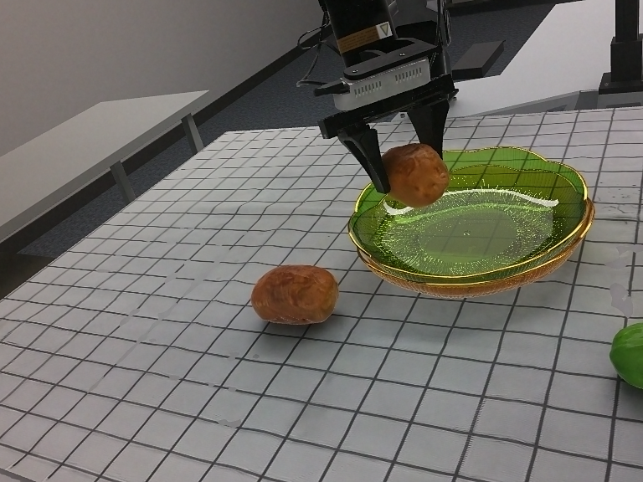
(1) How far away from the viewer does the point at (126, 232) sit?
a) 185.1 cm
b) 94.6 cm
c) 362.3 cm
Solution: b)
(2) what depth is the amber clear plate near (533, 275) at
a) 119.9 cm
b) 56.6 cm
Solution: b)
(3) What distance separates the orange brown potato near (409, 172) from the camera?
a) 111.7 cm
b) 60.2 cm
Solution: b)
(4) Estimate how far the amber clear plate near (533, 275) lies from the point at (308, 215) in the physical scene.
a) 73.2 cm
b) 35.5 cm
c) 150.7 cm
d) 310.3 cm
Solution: b)
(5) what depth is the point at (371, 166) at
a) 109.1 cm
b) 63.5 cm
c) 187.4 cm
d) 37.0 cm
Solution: b)
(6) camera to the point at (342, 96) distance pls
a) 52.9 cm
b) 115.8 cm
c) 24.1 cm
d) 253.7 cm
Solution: a)
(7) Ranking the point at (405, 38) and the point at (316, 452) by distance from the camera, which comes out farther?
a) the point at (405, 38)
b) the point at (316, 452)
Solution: a)
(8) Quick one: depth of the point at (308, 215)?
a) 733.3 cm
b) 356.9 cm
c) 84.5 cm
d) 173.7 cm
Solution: c)
